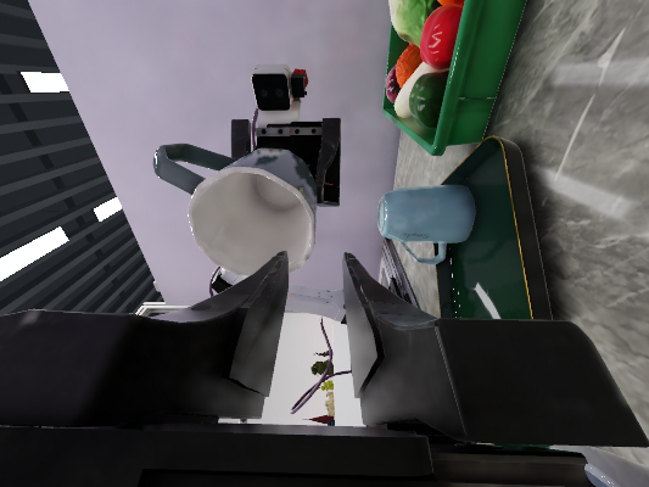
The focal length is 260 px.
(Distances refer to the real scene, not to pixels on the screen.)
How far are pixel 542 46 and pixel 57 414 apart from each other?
360mm

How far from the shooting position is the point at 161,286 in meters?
1.005

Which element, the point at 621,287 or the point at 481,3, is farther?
the point at 481,3

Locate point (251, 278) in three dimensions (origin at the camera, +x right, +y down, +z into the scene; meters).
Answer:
(-0.030, 0.014, 0.104)

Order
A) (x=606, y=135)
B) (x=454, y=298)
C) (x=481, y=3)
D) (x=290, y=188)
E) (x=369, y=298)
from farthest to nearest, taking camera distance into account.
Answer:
(x=454, y=298)
(x=481, y=3)
(x=606, y=135)
(x=290, y=188)
(x=369, y=298)

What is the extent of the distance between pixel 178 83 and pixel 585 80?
0.780 metres

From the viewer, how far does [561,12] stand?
212 millimetres

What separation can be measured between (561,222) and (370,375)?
9.15 inches

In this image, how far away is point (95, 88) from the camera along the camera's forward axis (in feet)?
2.144

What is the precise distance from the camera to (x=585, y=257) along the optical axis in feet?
0.638

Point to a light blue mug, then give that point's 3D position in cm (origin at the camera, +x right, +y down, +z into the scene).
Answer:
[438, 203], at (14.7, -5.1, 33.3)

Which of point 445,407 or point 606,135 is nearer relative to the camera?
point 445,407

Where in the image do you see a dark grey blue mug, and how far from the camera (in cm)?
[267, 217], 26.1 cm

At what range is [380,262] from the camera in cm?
94.0

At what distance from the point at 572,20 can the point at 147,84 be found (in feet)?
2.680

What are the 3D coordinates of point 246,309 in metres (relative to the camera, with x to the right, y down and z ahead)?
(-0.024, 0.020, 0.077)

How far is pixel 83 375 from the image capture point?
1.24 inches

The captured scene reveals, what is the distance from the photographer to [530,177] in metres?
0.246

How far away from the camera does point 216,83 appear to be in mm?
648
